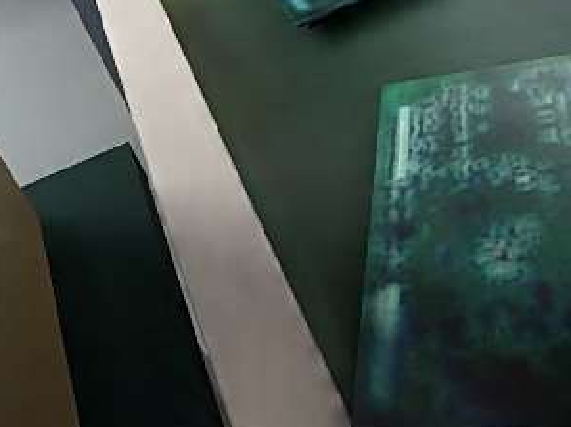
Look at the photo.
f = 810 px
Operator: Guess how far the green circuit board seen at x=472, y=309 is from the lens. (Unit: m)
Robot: 0.274m
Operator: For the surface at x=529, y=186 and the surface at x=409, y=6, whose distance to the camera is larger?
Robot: the surface at x=409, y=6
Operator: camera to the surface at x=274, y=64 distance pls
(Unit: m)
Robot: 0.448m
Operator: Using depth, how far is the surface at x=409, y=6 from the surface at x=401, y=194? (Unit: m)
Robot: 0.162m
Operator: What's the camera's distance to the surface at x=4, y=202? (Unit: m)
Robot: 0.377m
